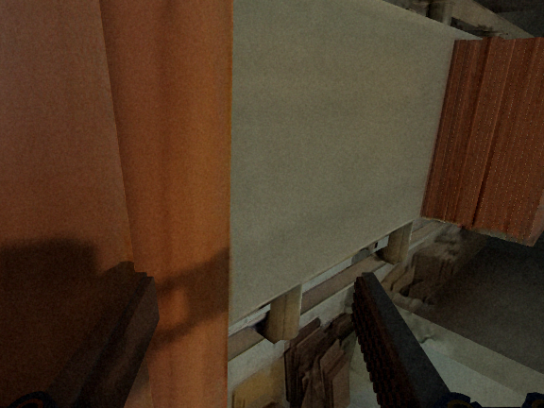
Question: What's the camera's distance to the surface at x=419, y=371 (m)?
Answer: Approximately 0.094 m.

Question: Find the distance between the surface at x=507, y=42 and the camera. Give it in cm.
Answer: I'd say 66.0 cm.

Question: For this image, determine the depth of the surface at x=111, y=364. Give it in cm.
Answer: I'd say 9.8 cm.

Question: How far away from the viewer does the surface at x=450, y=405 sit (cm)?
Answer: Roughly 8.0 cm from the viewpoint.

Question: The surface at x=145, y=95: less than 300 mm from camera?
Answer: Yes.

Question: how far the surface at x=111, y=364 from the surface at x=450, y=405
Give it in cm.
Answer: Roughly 8.5 cm.

